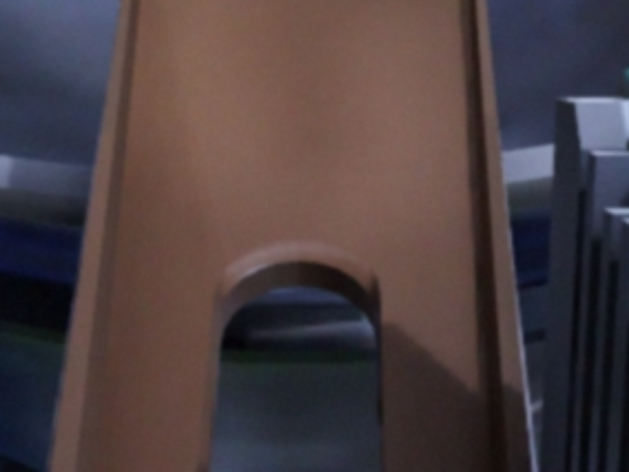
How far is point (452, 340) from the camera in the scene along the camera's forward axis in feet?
0.308

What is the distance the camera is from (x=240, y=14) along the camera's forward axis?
117mm

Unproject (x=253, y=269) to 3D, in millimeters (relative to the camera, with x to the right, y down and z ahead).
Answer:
(-4, 2, 99)

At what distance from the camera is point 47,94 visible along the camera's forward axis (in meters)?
0.261

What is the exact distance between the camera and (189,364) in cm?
9.3

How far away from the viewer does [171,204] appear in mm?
103

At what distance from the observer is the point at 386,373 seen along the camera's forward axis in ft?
0.301

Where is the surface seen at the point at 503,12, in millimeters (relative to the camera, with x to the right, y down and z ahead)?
(33, -40, 266)

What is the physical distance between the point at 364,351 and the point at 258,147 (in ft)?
0.141

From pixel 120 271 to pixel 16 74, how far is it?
0.171 metres

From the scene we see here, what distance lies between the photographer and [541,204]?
0.129m

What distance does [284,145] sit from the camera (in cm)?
10.6

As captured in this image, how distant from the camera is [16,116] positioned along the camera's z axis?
0.839 feet

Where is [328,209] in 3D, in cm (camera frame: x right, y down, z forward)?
(0.1, -0.2, 10.2)
